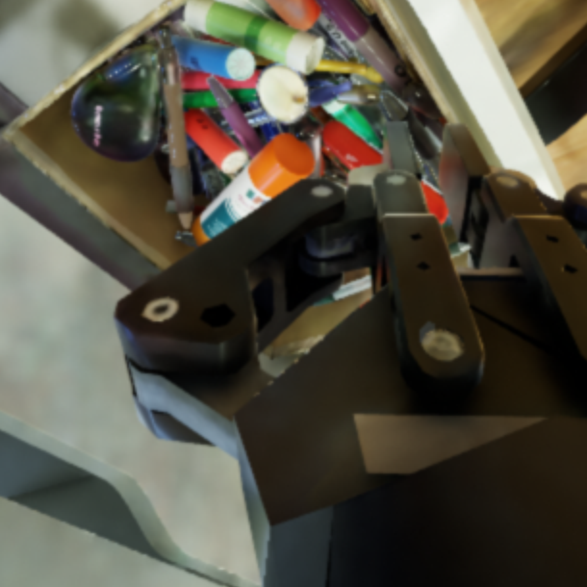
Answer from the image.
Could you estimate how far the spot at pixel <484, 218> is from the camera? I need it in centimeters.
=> around 12.3 centimeters
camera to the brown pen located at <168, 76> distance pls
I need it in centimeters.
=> around 24.9 centimeters
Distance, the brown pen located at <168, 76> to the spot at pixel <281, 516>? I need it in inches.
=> around 9.2 inches
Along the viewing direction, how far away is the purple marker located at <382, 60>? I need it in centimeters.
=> around 23.7 centimeters
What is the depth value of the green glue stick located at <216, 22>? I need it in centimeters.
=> around 24.9 centimeters
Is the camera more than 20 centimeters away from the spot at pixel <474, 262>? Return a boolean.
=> false
